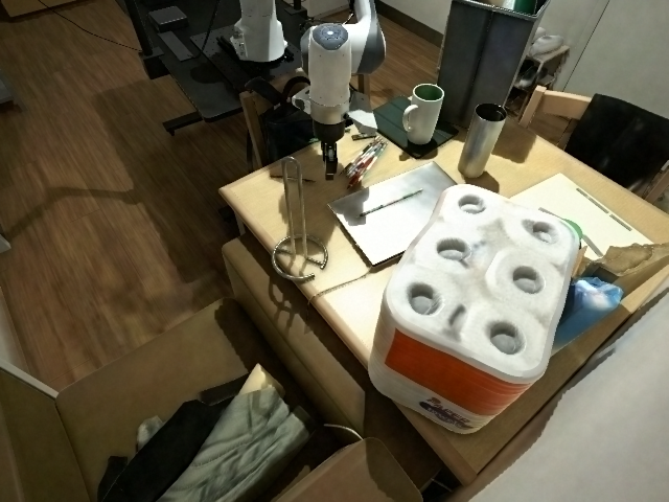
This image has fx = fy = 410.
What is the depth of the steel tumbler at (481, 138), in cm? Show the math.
Real size ~ 20.1 cm
Endpoints: (469, 177), (494, 103)
Apparent size = sqrt((494 - 469)**2 + (177 - 103)**2) = 78 px
Depth = focal length * real size / apparent size = 410 * 20.1 / 78 = 105.7 cm
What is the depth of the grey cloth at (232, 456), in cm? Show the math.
Real size ~ 18.5 cm
Endpoints: (207, 437), (270, 485)
Apparent size = sqrt((270 - 207)**2 + (485 - 437)**2) = 79 px
Depth = focal length * real size / apparent size = 410 * 18.5 / 79 = 96.0 cm
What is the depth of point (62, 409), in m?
1.066
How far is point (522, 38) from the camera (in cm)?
100.9
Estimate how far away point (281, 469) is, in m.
0.960
